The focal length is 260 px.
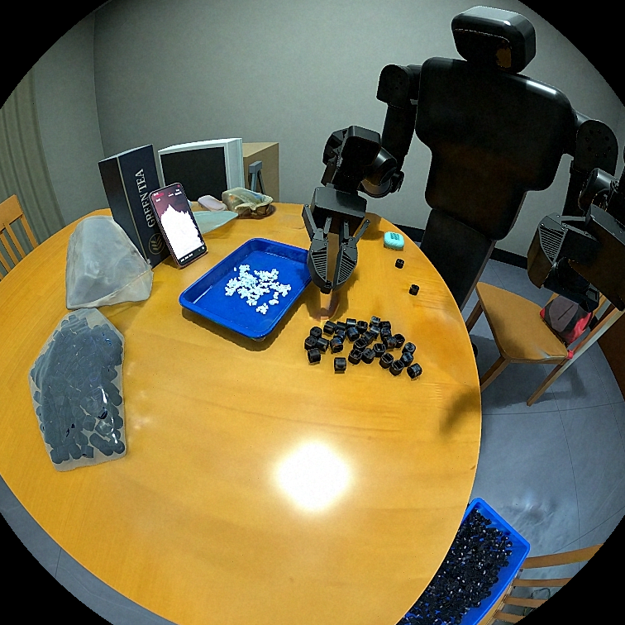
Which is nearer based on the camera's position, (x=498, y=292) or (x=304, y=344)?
(x=304, y=344)

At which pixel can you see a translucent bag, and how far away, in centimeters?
[105,245], 34.3 centimeters

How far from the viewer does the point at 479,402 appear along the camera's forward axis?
0.893 ft

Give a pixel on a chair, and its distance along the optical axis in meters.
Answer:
(35, 245), 0.635 meters

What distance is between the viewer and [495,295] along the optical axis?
92.9 centimetres

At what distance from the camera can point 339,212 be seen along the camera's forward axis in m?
0.343

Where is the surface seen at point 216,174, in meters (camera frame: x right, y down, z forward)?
(-0.416, -0.597, 0.943)

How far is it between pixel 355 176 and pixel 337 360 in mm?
269

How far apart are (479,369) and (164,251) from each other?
4.861 ft

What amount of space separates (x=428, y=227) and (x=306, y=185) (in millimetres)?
1669

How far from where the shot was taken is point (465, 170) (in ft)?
1.382

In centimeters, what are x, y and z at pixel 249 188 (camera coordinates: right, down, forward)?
(-31.4, -61.7, 114.5)

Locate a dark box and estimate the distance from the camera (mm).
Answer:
[130, 174], 314 mm

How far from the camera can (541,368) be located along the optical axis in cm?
116.6

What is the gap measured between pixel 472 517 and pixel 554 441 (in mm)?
1104

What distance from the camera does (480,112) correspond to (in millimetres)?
305

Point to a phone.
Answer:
[188, 240]

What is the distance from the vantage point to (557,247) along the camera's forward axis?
114mm

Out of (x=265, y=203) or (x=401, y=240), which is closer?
(x=401, y=240)

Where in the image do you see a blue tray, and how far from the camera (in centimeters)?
(223, 308), 37.1 centimeters

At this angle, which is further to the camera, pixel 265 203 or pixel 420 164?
pixel 420 164

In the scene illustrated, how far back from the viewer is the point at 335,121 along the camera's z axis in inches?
61.61
